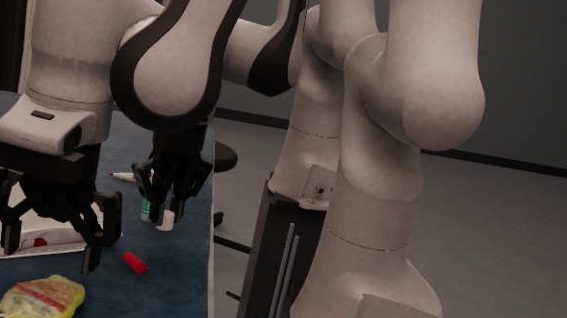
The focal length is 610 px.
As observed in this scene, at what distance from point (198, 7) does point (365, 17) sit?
0.601 m

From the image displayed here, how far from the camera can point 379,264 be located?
0.743 metres

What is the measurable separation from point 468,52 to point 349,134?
18.1 cm

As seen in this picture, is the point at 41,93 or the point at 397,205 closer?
the point at 41,93

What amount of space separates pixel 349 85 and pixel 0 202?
432mm

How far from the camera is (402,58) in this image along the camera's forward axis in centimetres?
64.2

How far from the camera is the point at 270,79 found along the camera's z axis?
896 millimetres

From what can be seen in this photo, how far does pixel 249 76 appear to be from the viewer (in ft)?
2.976

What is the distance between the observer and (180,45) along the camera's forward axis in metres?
0.554

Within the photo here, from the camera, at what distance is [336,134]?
1226 mm

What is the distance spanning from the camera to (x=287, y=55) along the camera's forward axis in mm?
893

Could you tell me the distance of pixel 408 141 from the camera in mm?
651

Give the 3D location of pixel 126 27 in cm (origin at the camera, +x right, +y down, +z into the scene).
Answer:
(-16.0, -13.4, 63.9)

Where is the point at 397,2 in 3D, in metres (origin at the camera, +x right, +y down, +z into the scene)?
(0.123, -0.169, 0.664)

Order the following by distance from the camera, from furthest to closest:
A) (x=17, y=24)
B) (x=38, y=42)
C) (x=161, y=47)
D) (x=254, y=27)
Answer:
(x=17, y=24)
(x=254, y=27)
(x=38, y=42)
(x=161, y=47)

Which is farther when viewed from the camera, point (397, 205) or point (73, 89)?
point (397, 205)

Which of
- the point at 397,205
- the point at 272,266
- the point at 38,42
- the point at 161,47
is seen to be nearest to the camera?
the point at 161,47

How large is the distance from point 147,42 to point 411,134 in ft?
0.903

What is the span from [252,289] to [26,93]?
757 mm

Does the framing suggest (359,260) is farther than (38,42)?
Yes

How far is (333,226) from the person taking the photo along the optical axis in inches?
29.77

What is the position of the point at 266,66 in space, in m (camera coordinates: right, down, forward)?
(-0.024, -0.132, 0.887)

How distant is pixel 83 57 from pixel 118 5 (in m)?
0.063
